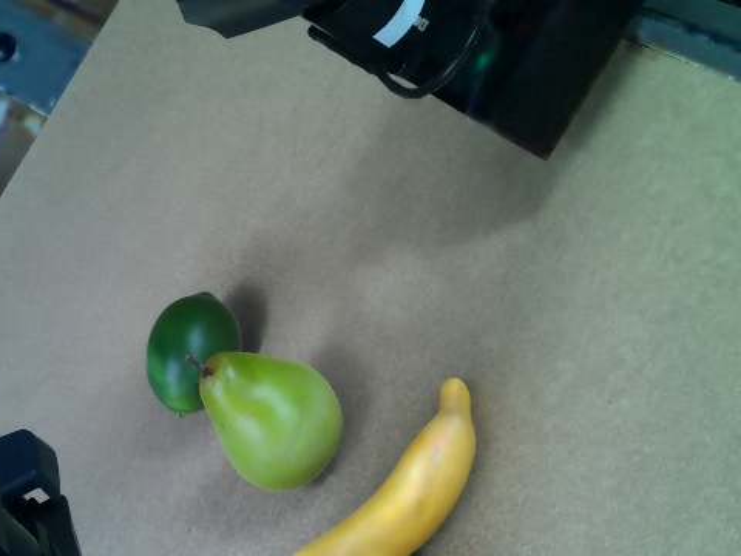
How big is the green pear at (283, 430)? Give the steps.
Physical size ≈ 8.3 cm
Endpoints: (248, 352), (307, 483)
Size in the image = √((307 - 248)² + (483 - 352)²) = 144 px
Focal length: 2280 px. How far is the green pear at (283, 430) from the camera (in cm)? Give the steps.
Distance = focal length × physical size / size in the image = 2280 × 8.3 / 144 = 131.4 cm
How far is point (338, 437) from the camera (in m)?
1.32
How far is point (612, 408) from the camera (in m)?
1.18
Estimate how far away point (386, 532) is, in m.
1.23
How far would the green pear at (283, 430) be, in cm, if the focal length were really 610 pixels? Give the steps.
Distance = focal length × physical size / size in the image = 610 × 8.3 / 144 = 35.2 cm
